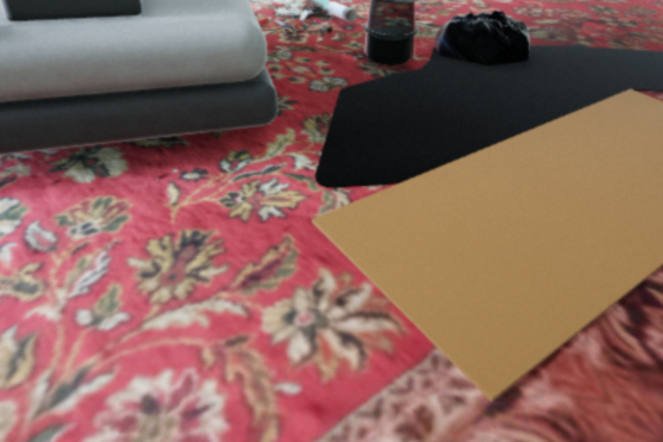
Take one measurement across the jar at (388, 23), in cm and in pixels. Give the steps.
Actual size ~ 10.4 cm
Edges: (366, 23), (415, 23)
Size in pixels = 415 - 366 = 49 px
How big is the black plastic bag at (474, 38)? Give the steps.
Actual size ~ 20.5 cm
Edges: (435, 38), (528, 38)
Size in pixels = 528 - 435 = 93 px
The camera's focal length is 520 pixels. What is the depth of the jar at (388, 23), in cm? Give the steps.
Distance = focal length * actual size / size in pixels = 520 * 10.4 / 49 = 110.4 cm
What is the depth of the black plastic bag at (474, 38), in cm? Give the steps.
Distance = focal length * actual size / size in pixels = 520 * 20.5 / 93 = 114.6 cm
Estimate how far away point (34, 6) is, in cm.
64.5
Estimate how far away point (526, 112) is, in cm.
93.9
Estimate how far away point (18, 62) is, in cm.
61.2
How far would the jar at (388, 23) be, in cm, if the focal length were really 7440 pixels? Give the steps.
Distance = focal length * actual size / size in pixels = 7440 * 10.4 / 49 = 1579.1 cm
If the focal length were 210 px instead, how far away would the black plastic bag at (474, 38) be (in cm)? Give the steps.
Distance = focal length * actual size / size in pixels = 210 * 20.5 / 93 = 46.3 cm
